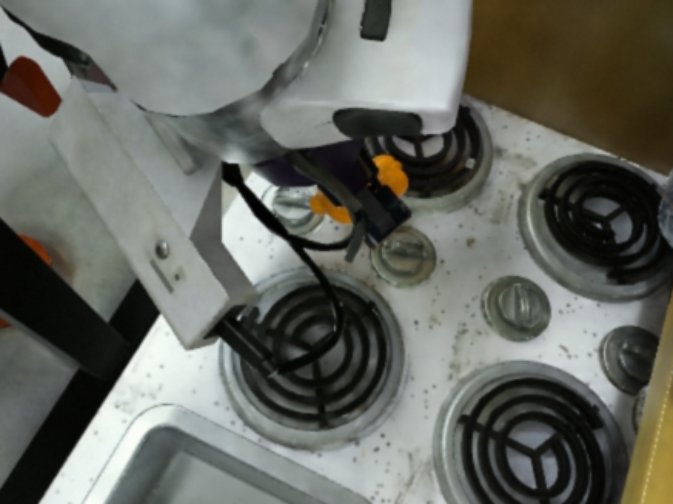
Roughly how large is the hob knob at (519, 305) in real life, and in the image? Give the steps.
Real size ≈ 3.5 cm
Opposite edges: (503, 289), (537, 323)
Apparent size = √((537 - 503)² + (323 - 289)²) = 48 px
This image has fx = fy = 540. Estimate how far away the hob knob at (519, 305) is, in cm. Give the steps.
Distance = focal length · real size / apparent size = 540 · 3.5 / 48 = 39.4 cm
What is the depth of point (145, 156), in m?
0.230
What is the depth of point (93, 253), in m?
1.022
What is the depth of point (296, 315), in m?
0.385
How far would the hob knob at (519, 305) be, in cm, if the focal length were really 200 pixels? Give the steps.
Distance = focal length · real size / apparent size = 200 · 3.5 / 48 = 14.6 cm
